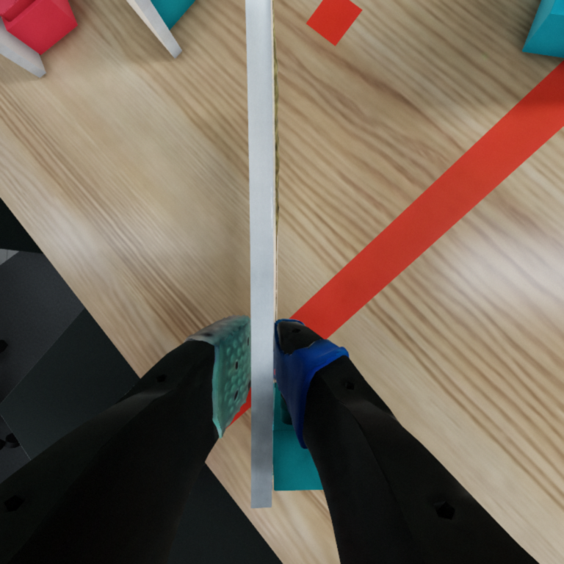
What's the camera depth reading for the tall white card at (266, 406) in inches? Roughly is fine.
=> Close to 3 in.
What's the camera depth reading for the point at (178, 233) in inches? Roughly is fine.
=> Close to 7 in.
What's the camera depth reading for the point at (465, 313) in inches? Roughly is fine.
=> Close to 5 in.
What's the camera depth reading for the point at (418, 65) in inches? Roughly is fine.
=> Close to 5 in.
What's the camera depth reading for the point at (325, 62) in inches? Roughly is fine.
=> Close to 6 in.
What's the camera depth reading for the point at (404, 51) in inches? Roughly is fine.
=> Close to 5 in.
